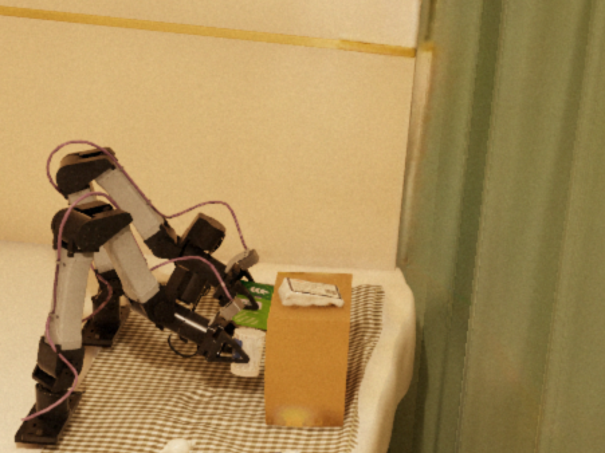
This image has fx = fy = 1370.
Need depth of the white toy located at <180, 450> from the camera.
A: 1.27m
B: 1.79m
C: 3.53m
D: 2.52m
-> D
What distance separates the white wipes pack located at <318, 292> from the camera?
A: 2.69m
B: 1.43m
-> A
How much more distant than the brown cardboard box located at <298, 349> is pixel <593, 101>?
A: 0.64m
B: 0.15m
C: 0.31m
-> A
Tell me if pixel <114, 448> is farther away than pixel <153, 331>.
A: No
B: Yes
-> A
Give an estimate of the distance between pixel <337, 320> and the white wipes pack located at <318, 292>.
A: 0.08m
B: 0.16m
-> A
